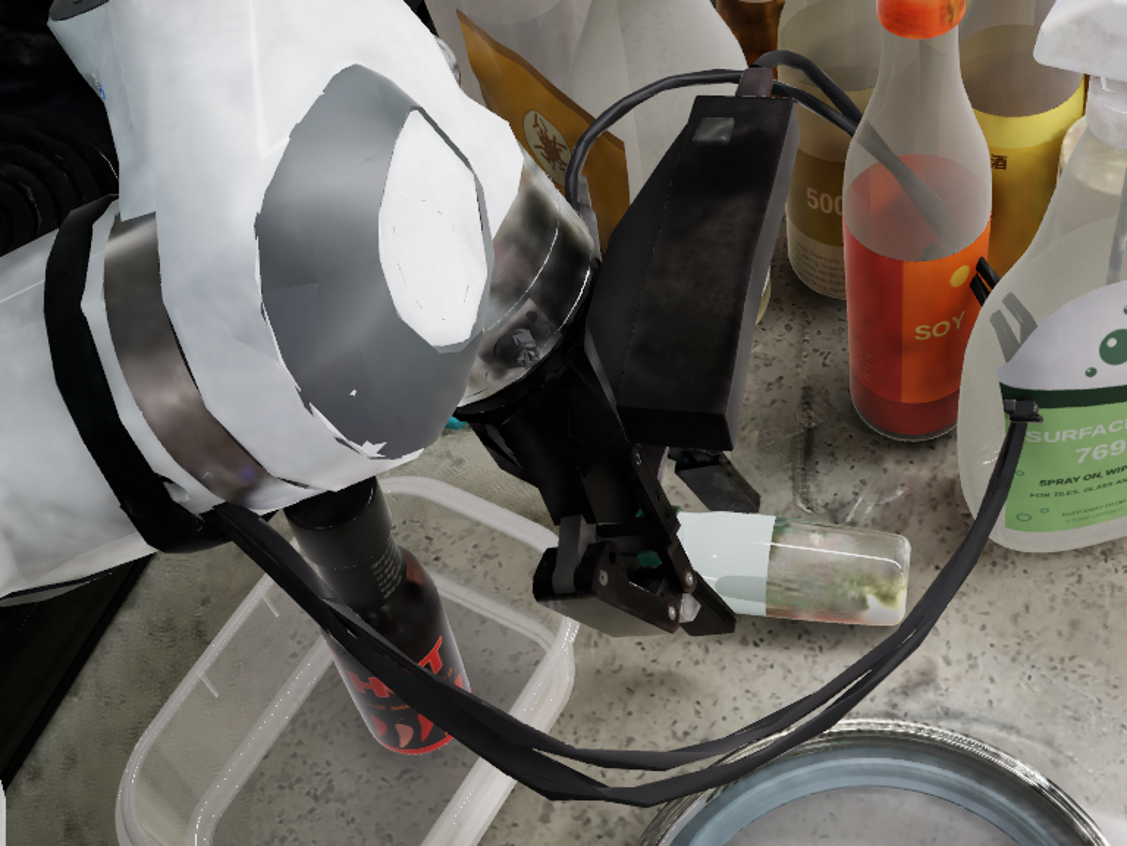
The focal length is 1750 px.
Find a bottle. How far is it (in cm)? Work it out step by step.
Location: (913, 103)
Opposite edges: (844, 232), (988, 232)
Size in pixels = 988 - 844 = 144 px
Real size ≈ 5.6 cm
Distance = focal length · real size / size in pixels = 1750 · 5.6 / 144 = 68.1 cm
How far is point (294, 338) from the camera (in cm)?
42.9
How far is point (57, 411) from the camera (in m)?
0.46
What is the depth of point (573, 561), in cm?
61.9
